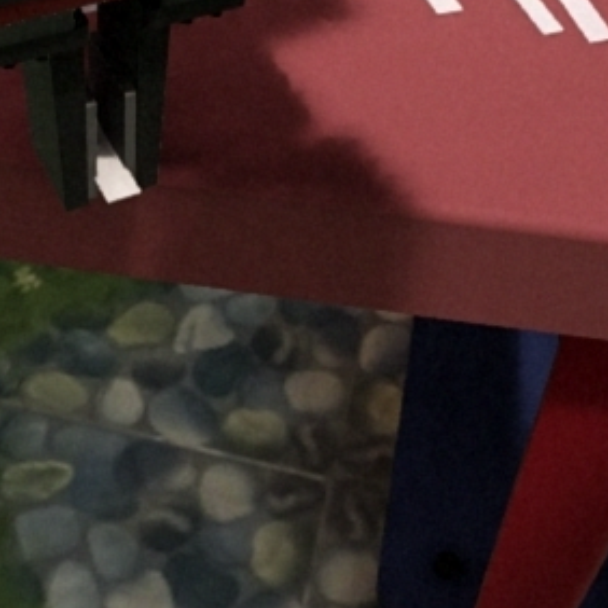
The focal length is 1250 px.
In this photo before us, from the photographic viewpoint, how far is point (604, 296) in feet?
1.281

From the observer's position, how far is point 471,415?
910 mm

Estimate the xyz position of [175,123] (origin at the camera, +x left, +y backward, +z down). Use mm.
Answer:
(39, -378, -55)

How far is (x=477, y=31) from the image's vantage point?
42.0 centimetres

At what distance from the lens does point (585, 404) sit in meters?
0.452

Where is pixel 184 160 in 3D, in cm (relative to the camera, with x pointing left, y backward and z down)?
(3.5, -36.9, -4.3)

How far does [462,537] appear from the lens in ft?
2.785

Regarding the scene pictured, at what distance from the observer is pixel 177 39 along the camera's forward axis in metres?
0.402

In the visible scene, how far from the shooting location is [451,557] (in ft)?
2.717

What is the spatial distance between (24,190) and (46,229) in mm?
17

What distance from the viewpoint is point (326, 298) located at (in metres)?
0.401

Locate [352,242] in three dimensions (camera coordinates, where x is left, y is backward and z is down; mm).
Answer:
(-15, -380, -19)

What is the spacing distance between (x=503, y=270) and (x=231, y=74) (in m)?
0.105

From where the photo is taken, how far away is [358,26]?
0.415 meters
